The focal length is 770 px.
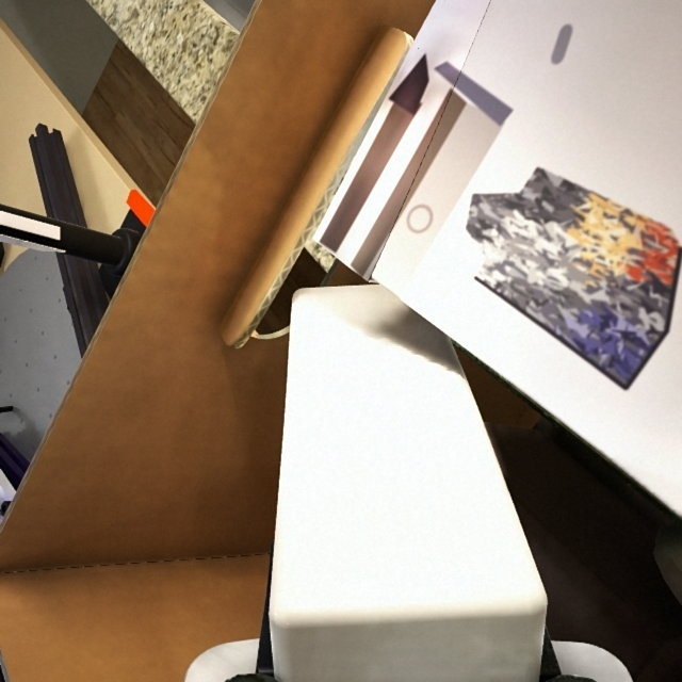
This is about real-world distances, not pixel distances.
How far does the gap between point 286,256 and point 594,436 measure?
10.5cm

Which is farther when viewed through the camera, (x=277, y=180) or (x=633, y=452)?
(x=277, y=180)

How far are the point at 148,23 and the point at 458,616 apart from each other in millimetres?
768

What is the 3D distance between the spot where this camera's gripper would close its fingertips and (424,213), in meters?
0.080

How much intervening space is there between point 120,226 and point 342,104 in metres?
0.512

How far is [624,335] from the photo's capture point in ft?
0.478

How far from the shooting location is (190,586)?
0.963 feet

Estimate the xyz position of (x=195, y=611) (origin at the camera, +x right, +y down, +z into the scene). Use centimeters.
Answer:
(-5.4, 10.0, 28.5)

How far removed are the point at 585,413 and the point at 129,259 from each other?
1.827 feet

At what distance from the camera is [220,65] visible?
0.664 meters

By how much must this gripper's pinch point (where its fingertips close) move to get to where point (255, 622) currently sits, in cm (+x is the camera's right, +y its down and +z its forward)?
(-4.4, 5.9, 13.7)

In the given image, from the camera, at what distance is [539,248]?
15.7 centimetres

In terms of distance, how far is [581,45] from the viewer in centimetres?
15.6

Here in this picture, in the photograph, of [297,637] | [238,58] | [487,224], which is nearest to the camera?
[297,637]

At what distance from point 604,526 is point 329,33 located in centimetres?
21.1

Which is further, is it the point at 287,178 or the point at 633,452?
the point at 287,178

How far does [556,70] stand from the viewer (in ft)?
0.519

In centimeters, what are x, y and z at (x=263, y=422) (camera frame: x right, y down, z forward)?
(-2.8, 3.0, 28.3)

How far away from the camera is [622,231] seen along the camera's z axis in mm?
147

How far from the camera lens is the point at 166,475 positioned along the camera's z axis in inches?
10.62

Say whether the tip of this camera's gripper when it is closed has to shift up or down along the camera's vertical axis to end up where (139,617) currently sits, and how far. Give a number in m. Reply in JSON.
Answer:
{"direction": "down", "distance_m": 0.046}

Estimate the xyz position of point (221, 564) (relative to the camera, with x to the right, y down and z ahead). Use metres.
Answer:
(-0.049, 0.091, 0.314)

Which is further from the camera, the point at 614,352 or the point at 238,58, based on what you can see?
the point at 238,58

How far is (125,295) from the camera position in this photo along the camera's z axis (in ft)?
0.712

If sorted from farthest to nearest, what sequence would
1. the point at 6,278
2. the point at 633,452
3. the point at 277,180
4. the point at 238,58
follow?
the point at 6,278, the point at 277,180, the point at 238,58, the point at 633,452

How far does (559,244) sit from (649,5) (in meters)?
0.048

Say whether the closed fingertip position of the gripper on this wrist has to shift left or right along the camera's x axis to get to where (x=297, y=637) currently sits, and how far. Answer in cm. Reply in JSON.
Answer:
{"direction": "left", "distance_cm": 1.7}
